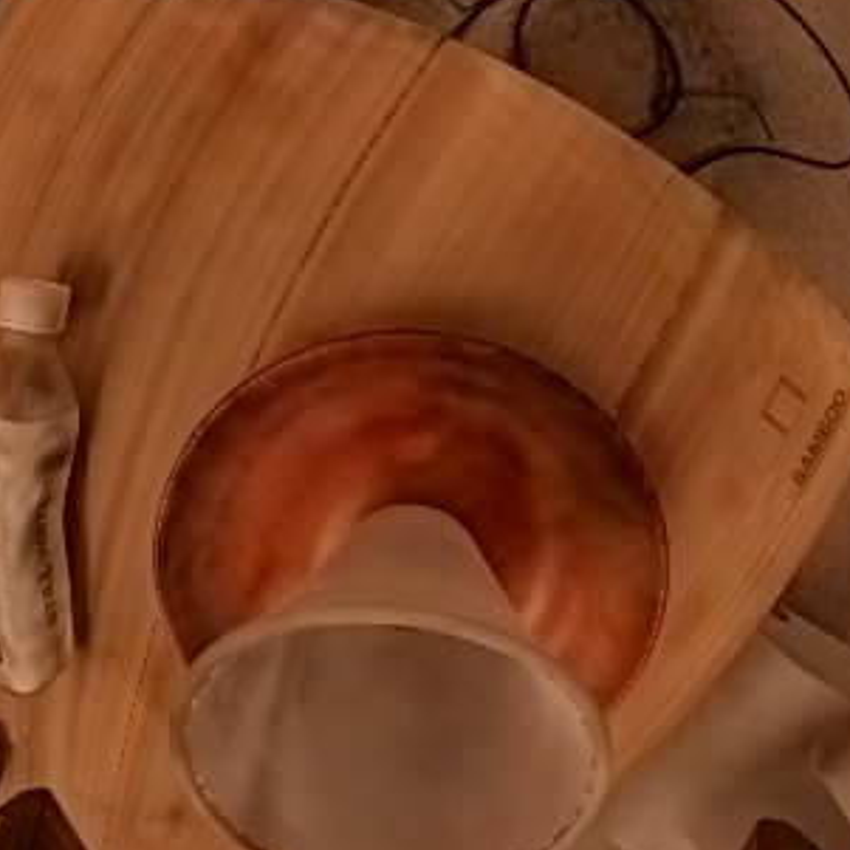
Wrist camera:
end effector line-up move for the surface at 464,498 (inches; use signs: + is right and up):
[0.8, 1.2]
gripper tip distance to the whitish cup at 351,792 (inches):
2.7
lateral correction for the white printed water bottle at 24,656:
left
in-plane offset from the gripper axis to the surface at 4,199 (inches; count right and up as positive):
[-9.0, 7.6]
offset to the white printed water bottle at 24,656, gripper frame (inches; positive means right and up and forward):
[-8.0, -1.7, 4.0]
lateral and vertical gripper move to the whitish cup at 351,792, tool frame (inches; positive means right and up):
[-0.8, -1.6]
